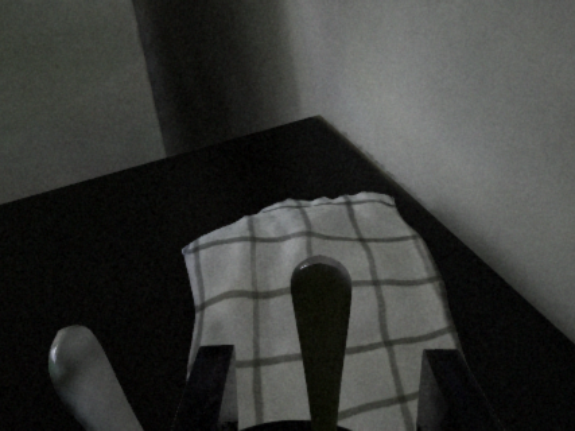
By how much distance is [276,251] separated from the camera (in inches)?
13.25

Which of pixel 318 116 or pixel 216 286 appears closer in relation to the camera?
pixel 216 286

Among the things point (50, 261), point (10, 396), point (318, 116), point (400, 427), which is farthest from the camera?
point (318, 116)

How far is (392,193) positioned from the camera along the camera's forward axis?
43.5 centimetres

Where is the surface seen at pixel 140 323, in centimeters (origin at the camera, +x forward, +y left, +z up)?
(34.2, 9.1, -6.8)

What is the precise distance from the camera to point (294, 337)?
305 millimetres

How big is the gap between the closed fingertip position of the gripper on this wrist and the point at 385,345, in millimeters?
190

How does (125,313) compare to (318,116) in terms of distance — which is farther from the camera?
(318,116)

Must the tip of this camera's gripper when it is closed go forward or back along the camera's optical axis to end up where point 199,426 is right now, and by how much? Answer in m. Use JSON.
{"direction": "back", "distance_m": 0.027}

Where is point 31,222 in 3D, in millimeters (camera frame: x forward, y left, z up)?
(426, 199, -6)

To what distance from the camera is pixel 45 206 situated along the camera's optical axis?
1.450 feet

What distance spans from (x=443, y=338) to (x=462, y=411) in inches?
8.25

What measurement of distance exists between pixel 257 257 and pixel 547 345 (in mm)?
176

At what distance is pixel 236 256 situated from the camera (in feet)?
1.079

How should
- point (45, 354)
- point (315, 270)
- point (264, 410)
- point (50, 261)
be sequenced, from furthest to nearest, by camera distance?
1. point (50, 261)
2. point (45, 354)
3. point (264, 410)
4. point (315, 270)

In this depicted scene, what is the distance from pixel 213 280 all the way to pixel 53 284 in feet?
0.411

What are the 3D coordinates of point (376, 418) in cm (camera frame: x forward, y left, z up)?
(26.0, -4.2, -9.6)

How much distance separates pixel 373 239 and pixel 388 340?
76 millimetres

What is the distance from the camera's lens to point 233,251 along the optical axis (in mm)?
332

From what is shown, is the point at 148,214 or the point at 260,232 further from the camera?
the point at 148,214

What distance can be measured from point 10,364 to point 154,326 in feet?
0.276

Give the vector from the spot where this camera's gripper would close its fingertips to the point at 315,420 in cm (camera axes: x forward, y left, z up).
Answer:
(3.7, 0.0, -2.1)

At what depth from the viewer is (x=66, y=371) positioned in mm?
127

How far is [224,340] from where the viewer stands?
0.998ft

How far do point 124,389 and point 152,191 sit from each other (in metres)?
0.187

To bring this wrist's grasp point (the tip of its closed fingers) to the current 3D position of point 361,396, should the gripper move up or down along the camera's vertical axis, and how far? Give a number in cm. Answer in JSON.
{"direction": "down", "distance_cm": 5.4}

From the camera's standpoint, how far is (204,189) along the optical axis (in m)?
0.451
